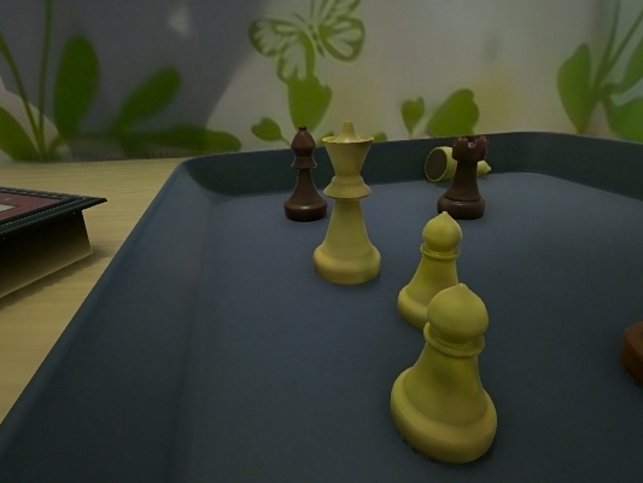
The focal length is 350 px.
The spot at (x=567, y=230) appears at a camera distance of seventeen centimetres.
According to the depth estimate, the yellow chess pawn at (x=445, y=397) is seven centimetres from the camera.
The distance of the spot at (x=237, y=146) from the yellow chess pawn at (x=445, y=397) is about thirty-eight centimetres.
